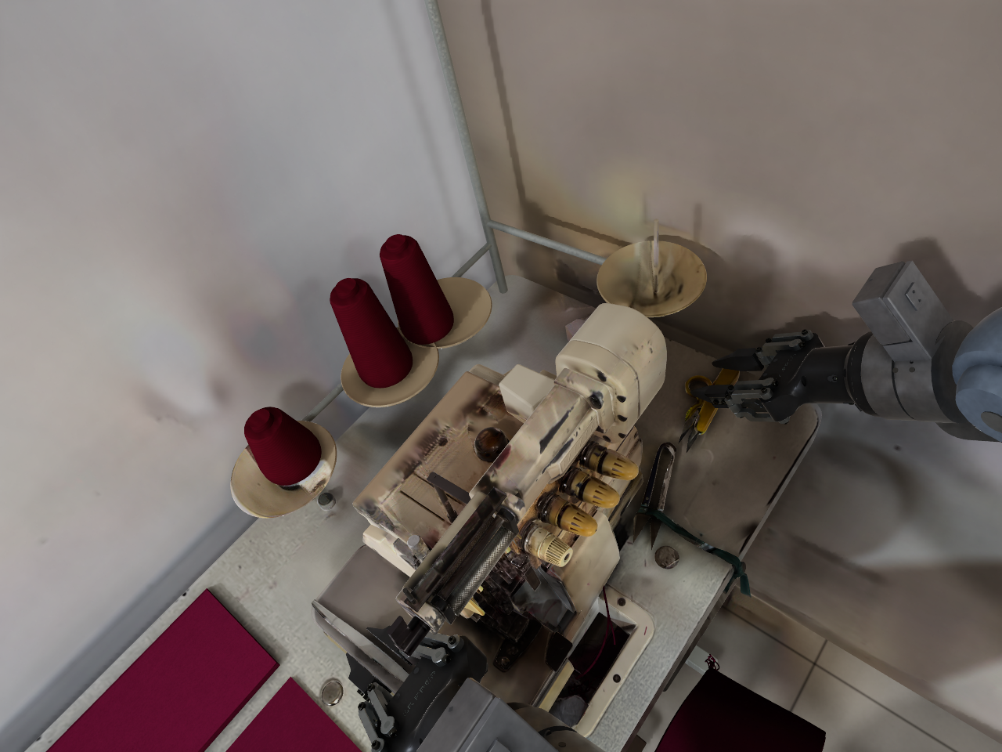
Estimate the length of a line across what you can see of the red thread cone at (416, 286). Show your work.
Physical size ≈ 5.0 cm
Edges: (392, 299), (435, 277)
Size in pixels = sqrt((435 - 392)^2 + (299 - 277)^2) = 48 px
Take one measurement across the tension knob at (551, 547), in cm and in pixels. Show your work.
Physical size ≈ 3.3 cm
Edges: (530, 537), (570, 557)
Size in pixels = sqrt((570 - 530)^2 + (557 - 537)^2) = 45 px
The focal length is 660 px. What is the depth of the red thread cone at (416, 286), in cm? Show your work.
Distance = focal length * physical size / size in pixels = 660 * 5.0 / 48 = 68.8 cm
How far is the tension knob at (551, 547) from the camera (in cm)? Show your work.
Distance = focal length * physical size / size in pixels = 660 * 3.3 / 45 = 48.4 cm
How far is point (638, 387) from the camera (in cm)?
43.1
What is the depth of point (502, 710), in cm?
30.1
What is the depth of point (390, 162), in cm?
74.2
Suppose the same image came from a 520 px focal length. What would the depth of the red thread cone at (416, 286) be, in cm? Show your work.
Distance = focal length * physical size / size in pixels = 520 * 5.0 / 48 = 54.2 cm
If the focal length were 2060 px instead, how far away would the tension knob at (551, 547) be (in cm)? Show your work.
Distance = focal length * physical size / size in pixels = 2060 * 3.3 / 45 = 151.1 cm
